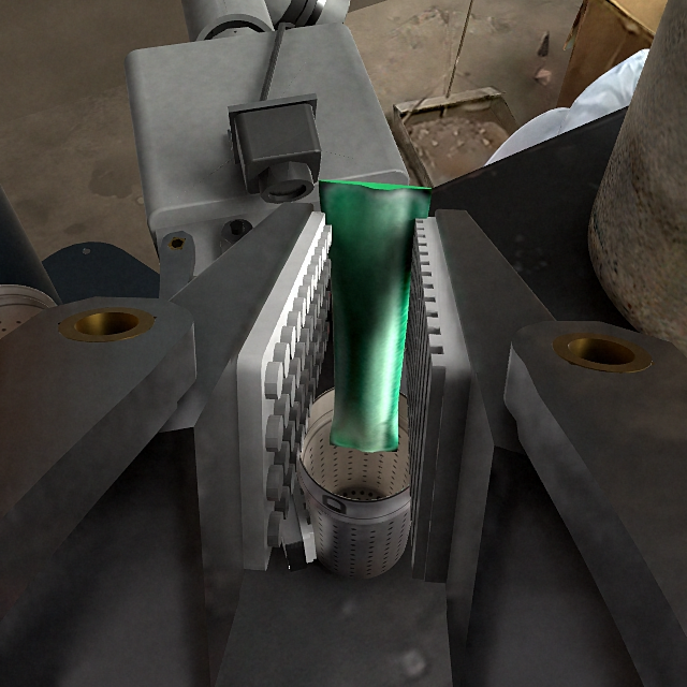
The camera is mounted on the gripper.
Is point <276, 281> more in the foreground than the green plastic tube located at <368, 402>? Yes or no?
yes
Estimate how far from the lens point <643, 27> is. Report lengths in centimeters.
115.2 centimeters
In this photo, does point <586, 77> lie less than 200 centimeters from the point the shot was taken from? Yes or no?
yes
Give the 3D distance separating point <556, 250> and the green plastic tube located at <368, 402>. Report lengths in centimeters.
16.8 centimeters
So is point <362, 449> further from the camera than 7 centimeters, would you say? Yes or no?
yes
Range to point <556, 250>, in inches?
10.8 inches
